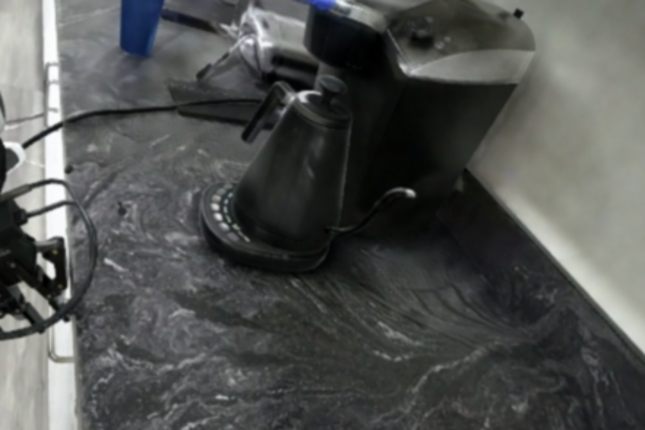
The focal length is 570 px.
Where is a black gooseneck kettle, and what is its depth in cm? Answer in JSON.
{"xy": [283, 209], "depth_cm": 69.0}
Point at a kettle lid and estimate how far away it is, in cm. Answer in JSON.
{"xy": [316, 107], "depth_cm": 65.5}
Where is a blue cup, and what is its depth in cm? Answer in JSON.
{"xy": [148, 13], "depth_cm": 104.5}
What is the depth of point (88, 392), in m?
0.512
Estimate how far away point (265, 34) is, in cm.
108.6
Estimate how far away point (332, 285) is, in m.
0.748
